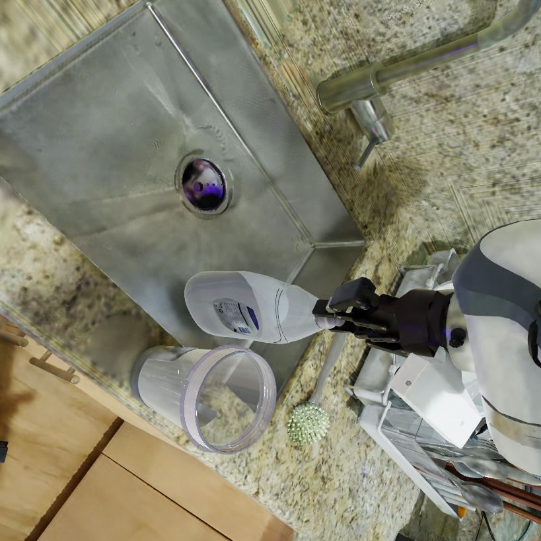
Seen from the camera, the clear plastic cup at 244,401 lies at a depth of 0.485 m.
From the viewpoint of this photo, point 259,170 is 0.859 m away.
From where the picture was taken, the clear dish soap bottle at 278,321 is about 0.582 m away.
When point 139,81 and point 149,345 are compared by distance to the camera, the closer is point 149,345.
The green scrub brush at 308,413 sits 0.698 m from the camera.
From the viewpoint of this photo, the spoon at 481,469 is 0.691 m away.
